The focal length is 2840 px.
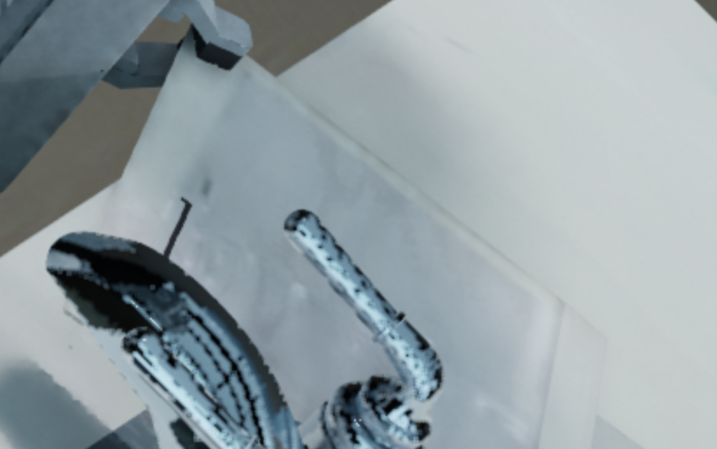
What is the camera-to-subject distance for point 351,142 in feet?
3.70

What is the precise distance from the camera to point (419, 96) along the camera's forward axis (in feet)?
3.90

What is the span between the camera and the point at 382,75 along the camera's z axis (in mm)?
1180

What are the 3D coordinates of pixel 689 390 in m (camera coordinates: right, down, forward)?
(0.136, 0.068, 1.168)

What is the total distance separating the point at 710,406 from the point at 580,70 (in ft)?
0.64

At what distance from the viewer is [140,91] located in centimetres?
234.0

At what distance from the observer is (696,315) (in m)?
1.21

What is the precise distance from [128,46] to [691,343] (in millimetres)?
281

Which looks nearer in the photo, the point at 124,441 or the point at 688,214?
the point at 124,441

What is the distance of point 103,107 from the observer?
2.29m

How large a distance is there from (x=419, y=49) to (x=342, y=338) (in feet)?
0.71

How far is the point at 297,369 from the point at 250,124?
124 mm

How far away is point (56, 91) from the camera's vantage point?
108.6 centimetres

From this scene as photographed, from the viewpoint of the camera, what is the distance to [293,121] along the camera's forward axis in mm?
1110

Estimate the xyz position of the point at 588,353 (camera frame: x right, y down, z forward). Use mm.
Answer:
(92, 51, 1133)
